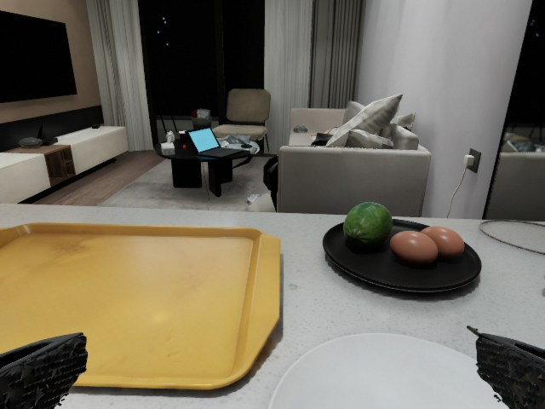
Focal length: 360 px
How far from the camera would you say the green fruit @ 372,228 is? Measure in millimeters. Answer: Estimated at 477 millimeters.
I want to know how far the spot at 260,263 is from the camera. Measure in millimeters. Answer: The depth is 427 millimeters.
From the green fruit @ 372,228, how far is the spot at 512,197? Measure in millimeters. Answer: About 1042 millimeters apart.
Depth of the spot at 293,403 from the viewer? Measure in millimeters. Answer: Approximately 269 millimeters.
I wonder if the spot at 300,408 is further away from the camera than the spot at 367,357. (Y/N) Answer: N
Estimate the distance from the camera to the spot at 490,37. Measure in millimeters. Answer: I'd estimate 1441 millimeters.
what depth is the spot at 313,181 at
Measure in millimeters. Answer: I'd estimate 2074 millimeters.
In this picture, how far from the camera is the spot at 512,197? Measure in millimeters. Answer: It's roughly 1251 millimeters from the lens.
